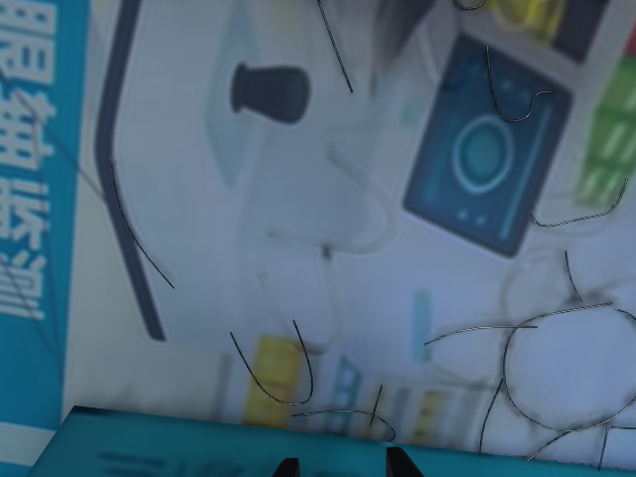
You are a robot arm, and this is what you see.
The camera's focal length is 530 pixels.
I want to know how far the spot at <530, 467> is from the camera. Use centimeters.
=> 20 cm
I want to know how far the spot at <403, 154> is from the camera. Use centimeters.
=> 17 cm
I want to know how far the spot at <306, 124> is from the camera. Use centimeters.
=> 17 cm
